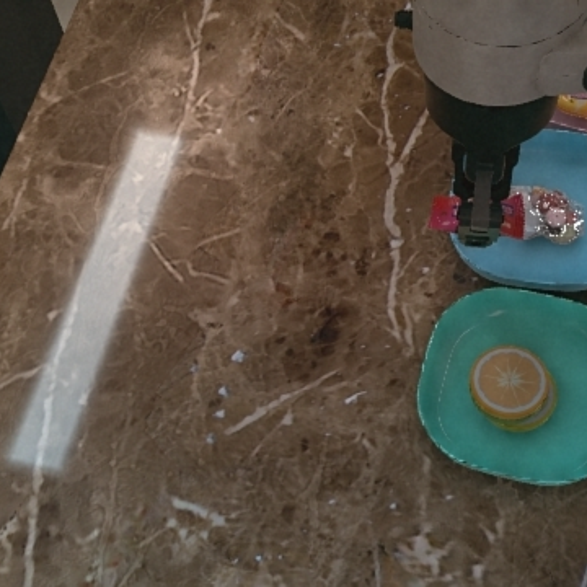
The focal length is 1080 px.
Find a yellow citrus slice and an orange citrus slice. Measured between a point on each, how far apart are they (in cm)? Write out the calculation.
Yellow citrus slice: at (550, 397), depth ≈ 70.4 cm
Orange citrus slice: at (501, 388), depth ≈ 69.1 cm
Gap across the image ≈ 3.4 cm
Depth gap = 70.4 - 69.1 = 1.3 cm
Total distance = √(gap across the image² + depth gap²) = √(3.4² + 1.3²) = 3.6 cm
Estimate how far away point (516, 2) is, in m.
0.489
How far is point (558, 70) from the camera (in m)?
0.529
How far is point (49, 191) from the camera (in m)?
0.830
